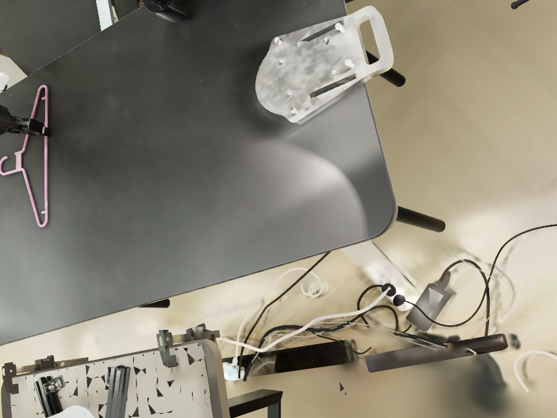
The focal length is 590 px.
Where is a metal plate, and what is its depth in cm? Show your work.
Position in the image: (296, 70)
Edge pixels: (258, 99), (383, 21)
Apparent size = √((383 − 258)² + (99 − 21)²) = 147 px
Physical size ≈ 28.6 cm
Depth = focal length × physical size / apparent size = 590 × 28.6 / 147 = 114.8 cm
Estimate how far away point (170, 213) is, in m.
1.312
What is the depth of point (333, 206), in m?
1.108
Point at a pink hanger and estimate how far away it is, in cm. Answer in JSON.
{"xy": [19, 154], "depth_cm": 160.7}
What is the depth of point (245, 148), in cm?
122.8
